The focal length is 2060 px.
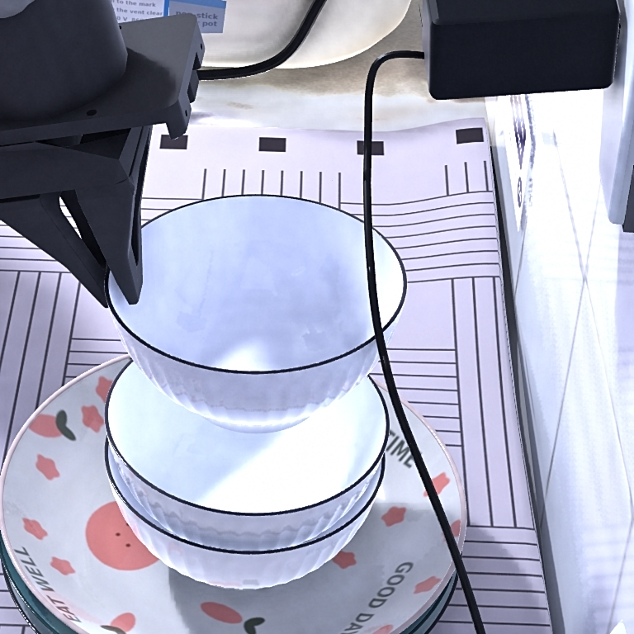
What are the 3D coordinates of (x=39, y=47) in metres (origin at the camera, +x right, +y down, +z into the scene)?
(-0.095, -0.092, 0.702)

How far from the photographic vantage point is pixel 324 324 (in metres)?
0.83

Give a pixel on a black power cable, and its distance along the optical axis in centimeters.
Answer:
(367, 116), 79.3 centimeters

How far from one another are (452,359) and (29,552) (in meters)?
0.27

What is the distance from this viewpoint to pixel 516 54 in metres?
0.77

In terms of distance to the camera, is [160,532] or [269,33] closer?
[160,532]

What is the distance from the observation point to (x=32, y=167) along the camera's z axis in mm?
729

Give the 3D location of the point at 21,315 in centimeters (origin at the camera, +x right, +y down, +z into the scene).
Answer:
(-15.1, -0.1, 104.8)

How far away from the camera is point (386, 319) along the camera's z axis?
0.80 metres

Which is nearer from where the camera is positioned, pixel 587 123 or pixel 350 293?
pixel 350 293

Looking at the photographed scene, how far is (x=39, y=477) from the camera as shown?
2.908ft

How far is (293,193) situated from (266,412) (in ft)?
1.28

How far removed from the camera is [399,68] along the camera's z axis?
4.139 ft

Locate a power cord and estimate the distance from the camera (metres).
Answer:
[230,73], 1.208 metres

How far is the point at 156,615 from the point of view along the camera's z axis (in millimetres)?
852

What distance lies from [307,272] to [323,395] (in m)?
0.09

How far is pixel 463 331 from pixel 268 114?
23.2cm

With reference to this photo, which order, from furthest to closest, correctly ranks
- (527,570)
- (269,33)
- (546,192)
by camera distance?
(269,33), (546,192), (527,570)

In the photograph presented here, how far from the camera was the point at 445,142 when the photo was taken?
117.2 centimetres
